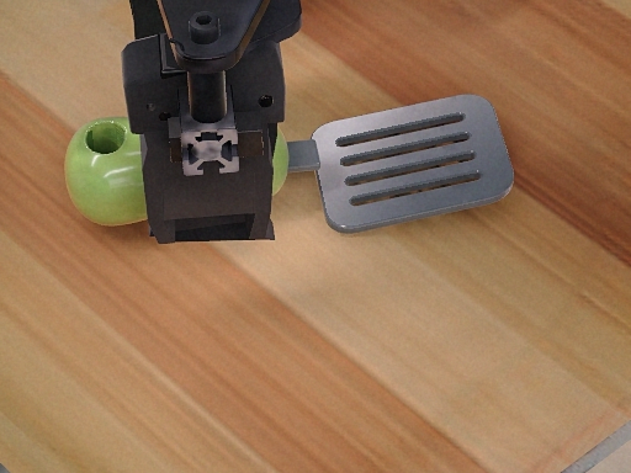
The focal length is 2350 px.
[request] From where this photo was taken, how far away is the spatula at (428,113)? Use centimeters.
[reply] Around 50.8 cm.
[request] From where this photo was taken, how far away is the spot at pixel (455,389)? Use centimeters.
[reply] Around 46.0 cm.
[request] From where this photo was taken, how far away is the spot at pixel (433,227)? Use centimeters.
[reply] Around 49.2 cm.
[request] From where this photo was taken, how far away is the spot at pixel (396,365)? Use centimeters.
[reply] Around 46.4 cm.
[request] From where this photo was taken, how far away is the spot at pixel (365,384)? Use centimeters.
[reply] Around 46.1 cm.
[request] From where this photo was taken, how far away is the spot at pixel (377,292)? Use centimeters.
[reply] Around 47.9 cm.
[request] Can you measure the spatula at (428,113) to the spot at pixel (396,365)? Use centimeters.
[reply] 6.8 cm
[request] Can you tell how far the spot at pixel (47,343) is from the camera? Use centimeters.
[reply] Maybe 46.9 cm.
